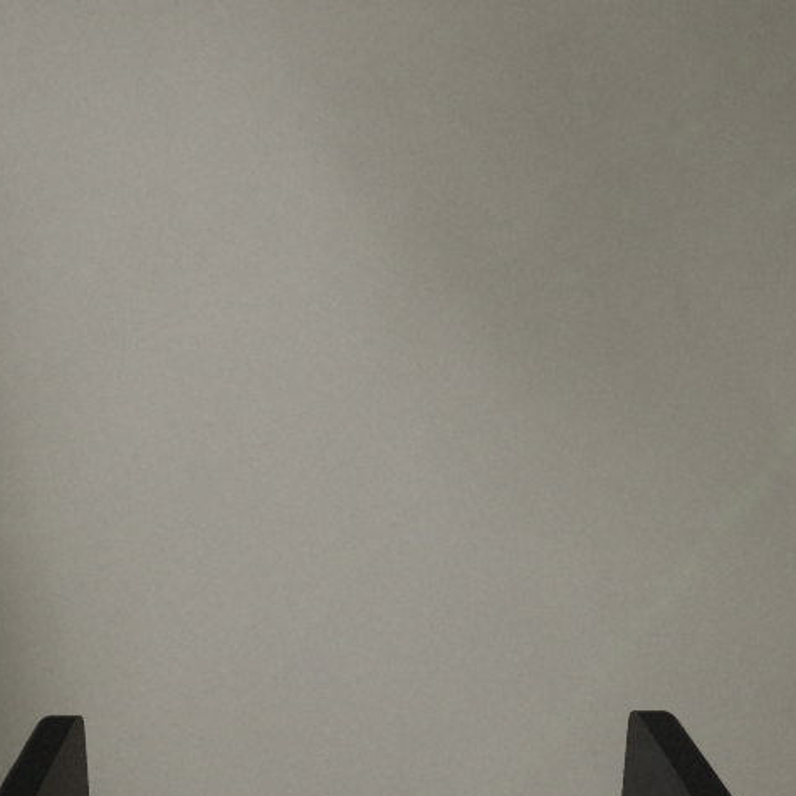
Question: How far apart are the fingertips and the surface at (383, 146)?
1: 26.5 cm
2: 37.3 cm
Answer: 2

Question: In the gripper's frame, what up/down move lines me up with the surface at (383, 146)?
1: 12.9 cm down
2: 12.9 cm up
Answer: 2

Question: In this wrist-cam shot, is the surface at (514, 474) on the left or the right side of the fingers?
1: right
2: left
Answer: 1

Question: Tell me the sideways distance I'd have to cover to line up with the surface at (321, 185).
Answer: 0.9 cm left

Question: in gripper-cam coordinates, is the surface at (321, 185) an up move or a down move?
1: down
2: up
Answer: 2

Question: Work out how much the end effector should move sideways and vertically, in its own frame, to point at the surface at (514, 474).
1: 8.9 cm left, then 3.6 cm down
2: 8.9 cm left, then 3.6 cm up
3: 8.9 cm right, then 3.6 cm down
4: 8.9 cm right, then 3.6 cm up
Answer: 3

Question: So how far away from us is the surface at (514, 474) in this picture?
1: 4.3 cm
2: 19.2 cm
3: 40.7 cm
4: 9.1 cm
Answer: 3

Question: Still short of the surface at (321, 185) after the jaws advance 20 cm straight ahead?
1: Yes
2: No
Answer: 1

